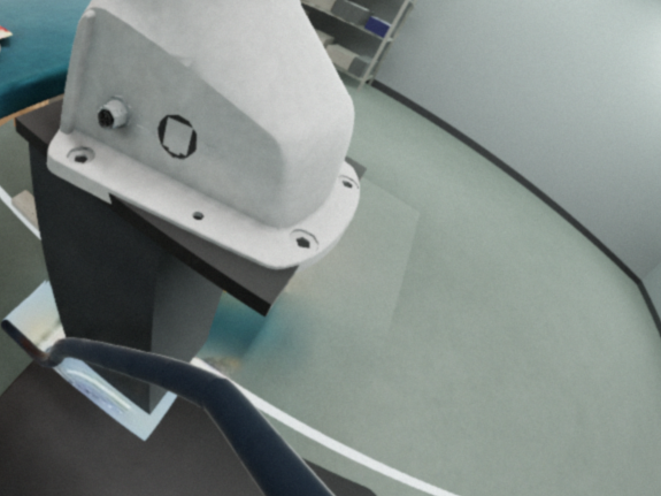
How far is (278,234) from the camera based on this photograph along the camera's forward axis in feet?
0.615

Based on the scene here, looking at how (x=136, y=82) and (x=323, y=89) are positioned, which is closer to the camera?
(x=136, y=82)

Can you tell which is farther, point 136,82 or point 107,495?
point 107,495

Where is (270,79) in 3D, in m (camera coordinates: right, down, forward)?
(-0.026, -0.075, 0.150)

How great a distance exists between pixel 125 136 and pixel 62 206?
0.323ft

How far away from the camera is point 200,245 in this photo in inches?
6.44

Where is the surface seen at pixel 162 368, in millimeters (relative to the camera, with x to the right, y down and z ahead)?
(-78, 57, 152)

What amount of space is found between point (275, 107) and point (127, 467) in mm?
623

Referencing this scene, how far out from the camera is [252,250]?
173 mm

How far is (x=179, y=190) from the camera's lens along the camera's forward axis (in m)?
0.177

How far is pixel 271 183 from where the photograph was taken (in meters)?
0.168

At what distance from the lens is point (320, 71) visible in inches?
6.91

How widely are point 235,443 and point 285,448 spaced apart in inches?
0.75

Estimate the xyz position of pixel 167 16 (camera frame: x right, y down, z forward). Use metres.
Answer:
(-0.073, -0.103, 0.130)

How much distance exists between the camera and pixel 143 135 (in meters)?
0.163

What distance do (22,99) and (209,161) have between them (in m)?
0.212

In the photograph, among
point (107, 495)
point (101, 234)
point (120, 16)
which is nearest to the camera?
point (120, 16)

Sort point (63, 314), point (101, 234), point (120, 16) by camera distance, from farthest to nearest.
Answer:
1. point (63, 314)
2. point (101, 234)
3. point (120, 16)

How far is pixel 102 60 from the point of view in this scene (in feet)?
0.458

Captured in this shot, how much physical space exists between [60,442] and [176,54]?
2.109 ft

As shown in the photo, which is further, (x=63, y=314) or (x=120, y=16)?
(x=63, y=314)

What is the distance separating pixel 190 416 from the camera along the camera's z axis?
59.1 cm

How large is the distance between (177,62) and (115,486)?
630mm
